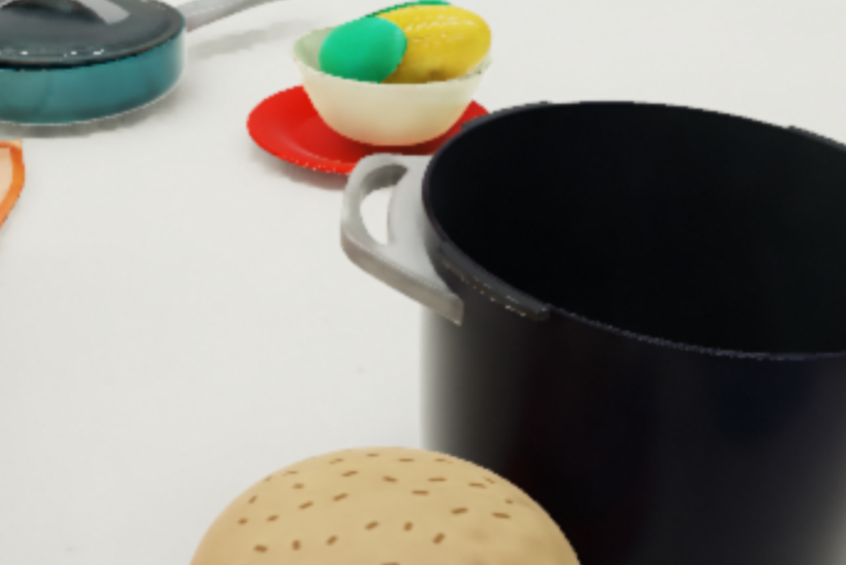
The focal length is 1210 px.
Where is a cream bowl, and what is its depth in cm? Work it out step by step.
Location: (349, 112)
Endpoints: (298, 75), (468, 103)
Span in the image = sqrt((468 - 298)**2 + (103 - 75)**2) = 172 px
Real span ~ 6.9 cm
Distance = focal length * real span / span in the image = 1210 * 6.9 / 172 = 48.5 cm
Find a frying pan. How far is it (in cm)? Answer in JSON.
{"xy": [99, 90], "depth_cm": 52.0}
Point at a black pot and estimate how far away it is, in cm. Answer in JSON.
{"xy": [765, 428], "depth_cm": 21.6}
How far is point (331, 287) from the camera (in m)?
0.399
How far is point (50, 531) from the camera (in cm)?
29.3
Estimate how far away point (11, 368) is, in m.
0.357
